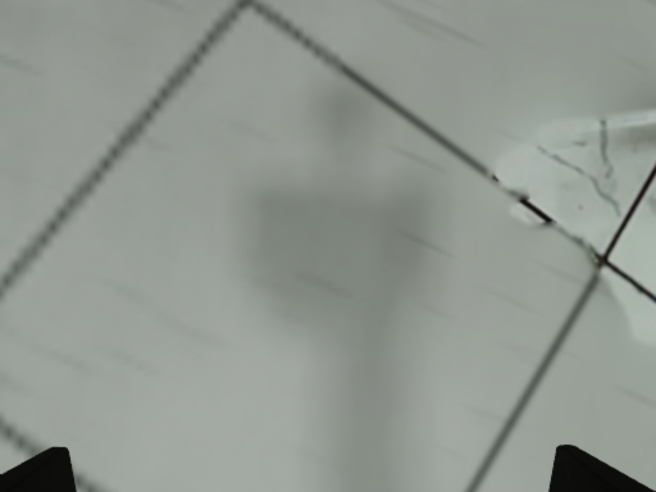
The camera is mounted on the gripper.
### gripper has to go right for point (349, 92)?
Yes.

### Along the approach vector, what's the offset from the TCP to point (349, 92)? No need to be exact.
~18 in.

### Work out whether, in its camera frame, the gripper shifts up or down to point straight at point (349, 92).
Up.

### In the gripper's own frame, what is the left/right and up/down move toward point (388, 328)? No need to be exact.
Right by 2 in, down by 6 in.

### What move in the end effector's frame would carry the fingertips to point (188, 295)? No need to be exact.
Left by 4 in, down by 5 in, forward by 13 in.

